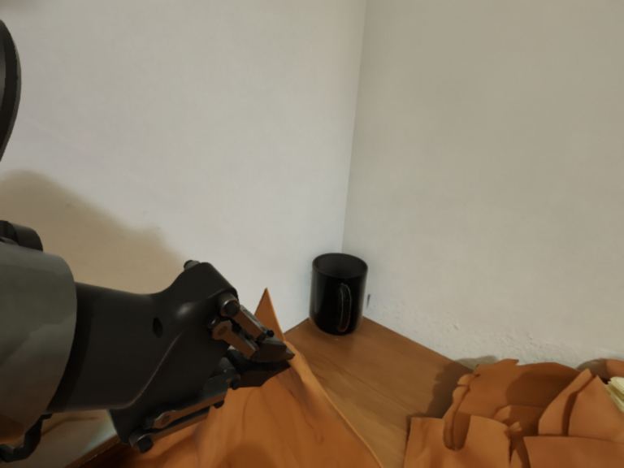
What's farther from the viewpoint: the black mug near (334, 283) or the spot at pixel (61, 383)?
The black mug near (334, 283) is deeper.
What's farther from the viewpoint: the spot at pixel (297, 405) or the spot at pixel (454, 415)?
The spot at pixel (454, 415) is deeper.
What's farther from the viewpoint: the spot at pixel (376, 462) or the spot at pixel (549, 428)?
The spot at pixel (549, 428) is deeper.
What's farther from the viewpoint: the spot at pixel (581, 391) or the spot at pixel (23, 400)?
The spot at pixel (581, 391) is deeper.
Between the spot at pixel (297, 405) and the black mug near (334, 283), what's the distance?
Roughly 25.2cm.
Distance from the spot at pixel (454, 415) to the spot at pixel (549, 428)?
The distance is about 9.5cm.
